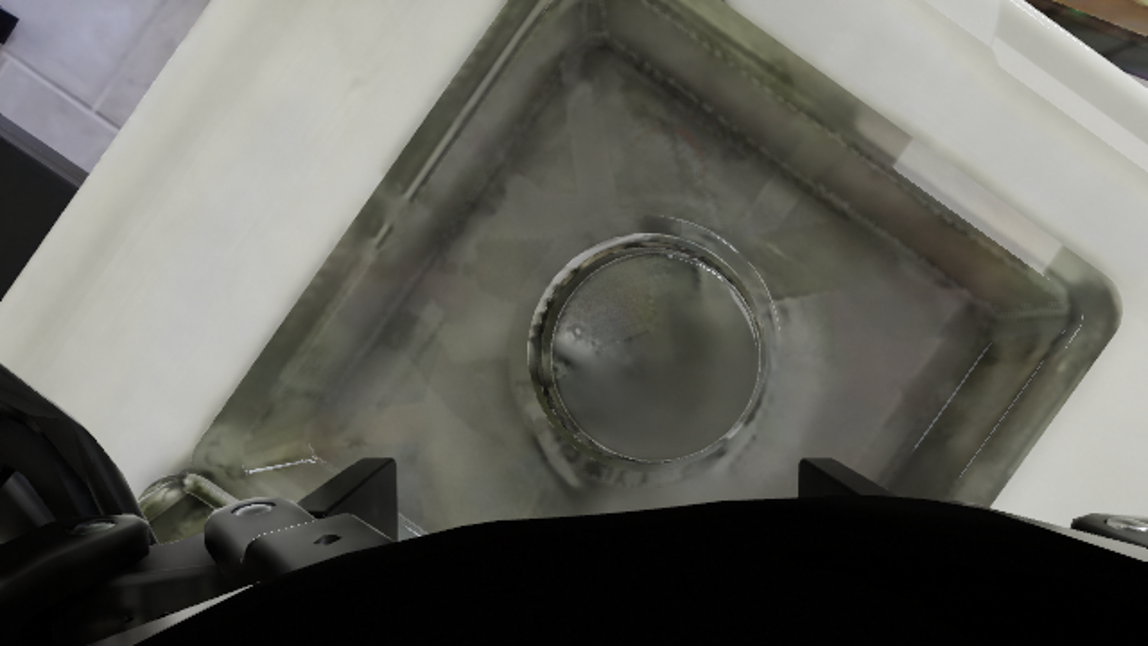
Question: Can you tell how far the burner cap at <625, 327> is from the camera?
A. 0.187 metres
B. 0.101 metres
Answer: A

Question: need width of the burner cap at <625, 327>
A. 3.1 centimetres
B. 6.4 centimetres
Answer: B

